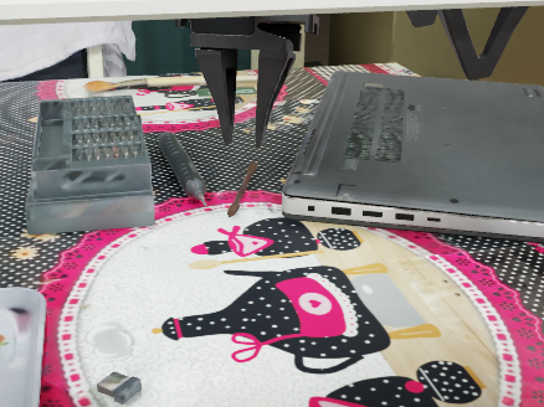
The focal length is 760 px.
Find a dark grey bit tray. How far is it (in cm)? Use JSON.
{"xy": [114, 168], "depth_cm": 53.1}
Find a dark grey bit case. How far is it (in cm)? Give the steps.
Position in the image: (127, 206)
Opposite edges: (24, 209), (153, 201)
Size in the image = √((153 − 24)² + (209 − 201)²) = 129 px
Actual size ≈ 8.8 cm
Depth = focal length × actual size ÷ size in the image = 760 × 8.8 ÷ 129 = 51.8 cm
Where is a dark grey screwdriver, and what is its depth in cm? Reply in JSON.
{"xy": [181, 164], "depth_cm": 61.3}
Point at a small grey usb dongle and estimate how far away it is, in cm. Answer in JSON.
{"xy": [123, 392], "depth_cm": 35.7}
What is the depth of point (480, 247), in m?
0.515
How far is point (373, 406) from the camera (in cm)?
36.0
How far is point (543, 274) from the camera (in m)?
0.480
